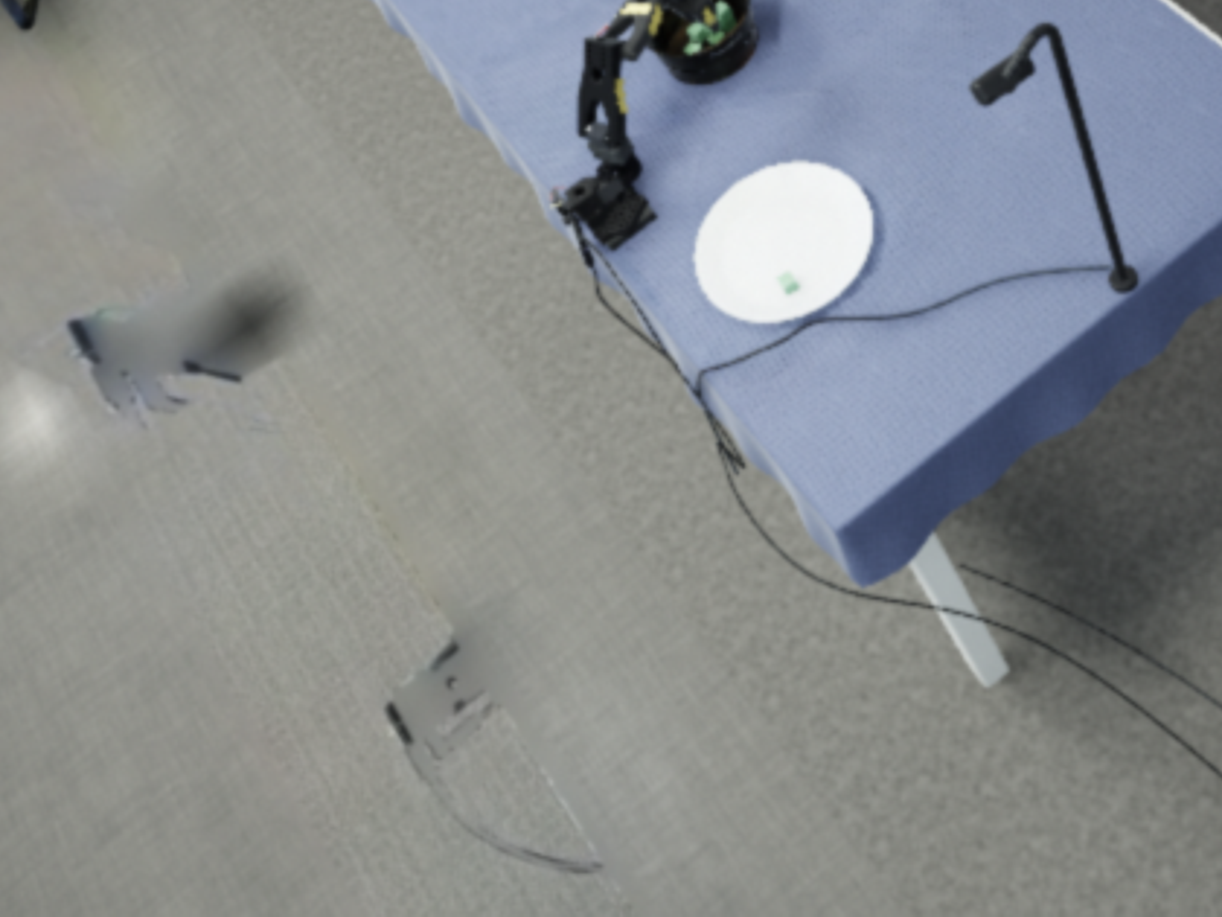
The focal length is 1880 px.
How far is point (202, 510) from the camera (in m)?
3.462
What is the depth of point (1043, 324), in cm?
230.8
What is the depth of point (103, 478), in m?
3.574
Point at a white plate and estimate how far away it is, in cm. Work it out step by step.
Pixel: (804, 219)
Edges: (701, 282), (866, 200)
Span in pixels = √((866 − 701)² + (282 − 200)²) = 184 px
Physical span ≈ 24.3 cm
Distance from the camera = focal length × physical span / span in pixels = 1880 × 24.3 / 184 = 248.3 cm
